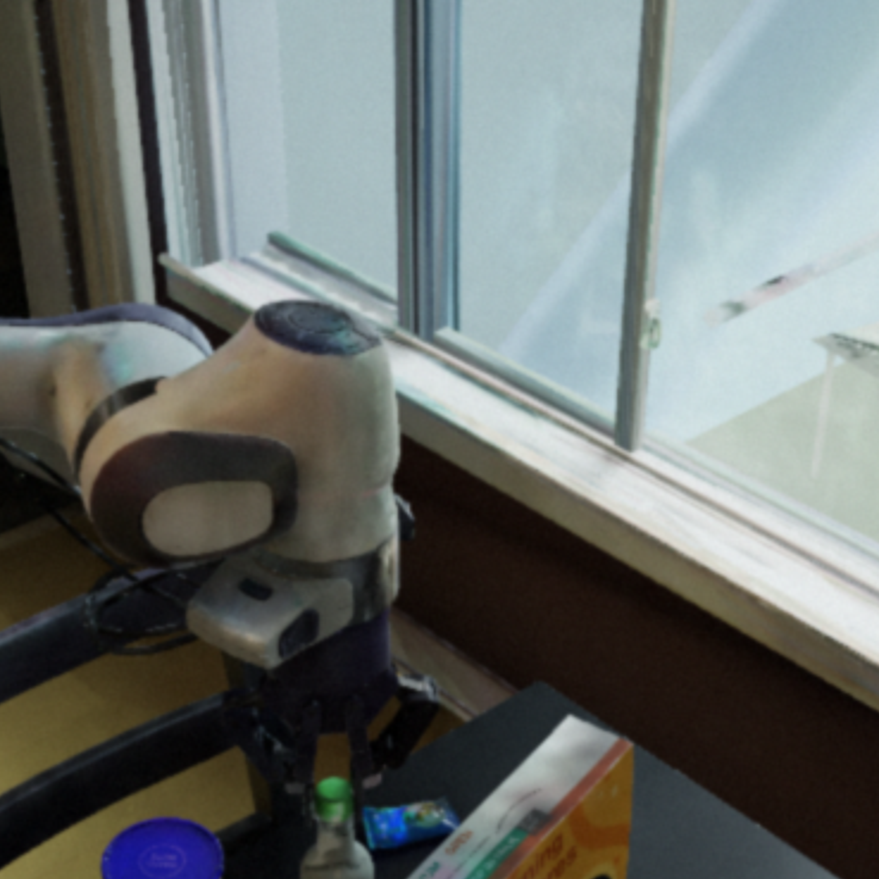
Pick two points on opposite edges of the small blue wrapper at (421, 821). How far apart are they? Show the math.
Real size: about 7.9 cm
Edges: (367, 829), (457, 816)
Size in pixels = sqrt((457 - 367)^2 + (829 - 816)^2) = 91 px
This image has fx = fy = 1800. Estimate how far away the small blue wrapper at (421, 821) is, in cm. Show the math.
Depth = focal length * real size / size in pixels = 1800 * 7.9 / 91 = 156.3 cm
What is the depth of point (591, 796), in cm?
113.7
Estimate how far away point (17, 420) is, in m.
1.030
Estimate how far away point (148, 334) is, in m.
1.018
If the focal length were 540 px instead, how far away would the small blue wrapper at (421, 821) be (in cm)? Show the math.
Depth = focal length * real size / size in pixels = 540 * 7.9 / 91 = 46.9 cm
